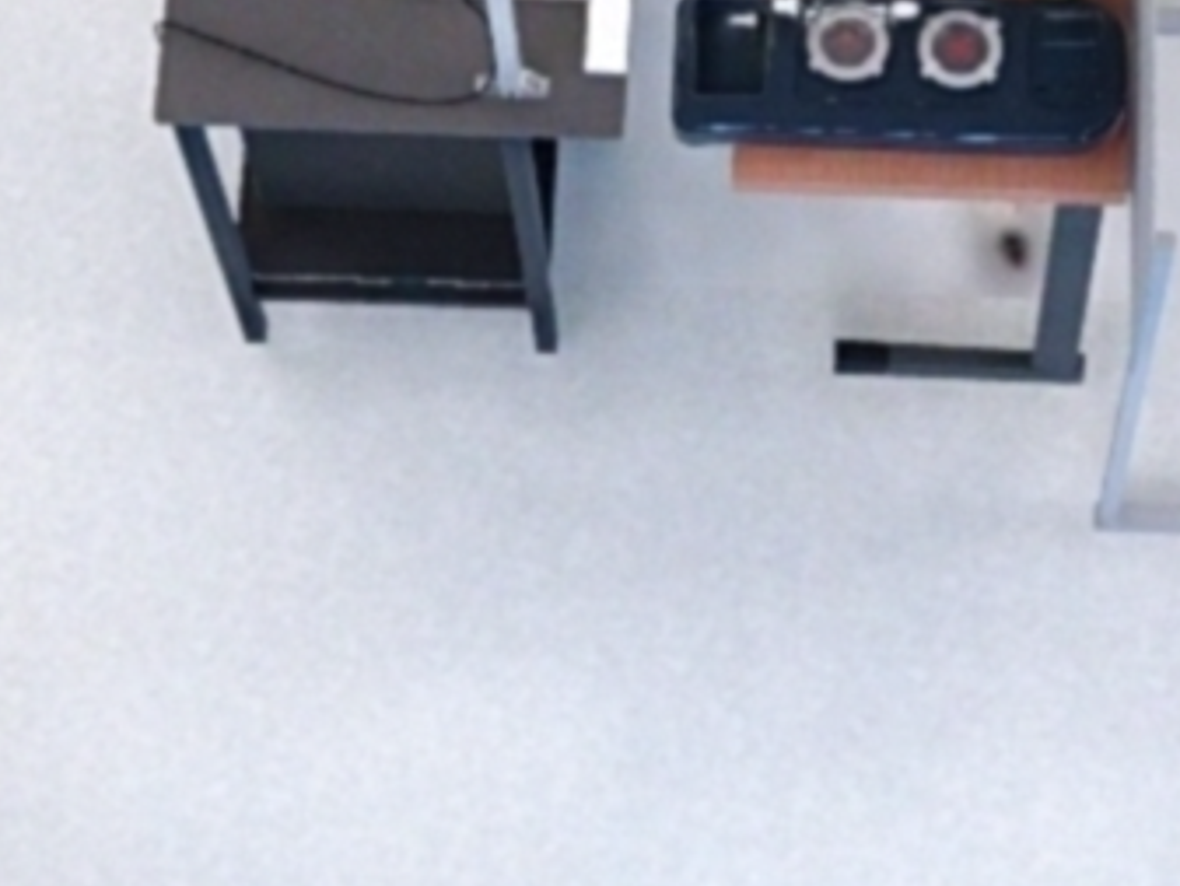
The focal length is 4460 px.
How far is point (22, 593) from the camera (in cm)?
500.6
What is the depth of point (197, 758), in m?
4.93
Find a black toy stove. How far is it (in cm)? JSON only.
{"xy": [842, 54], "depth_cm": 445.0}
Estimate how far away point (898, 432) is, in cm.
508.2
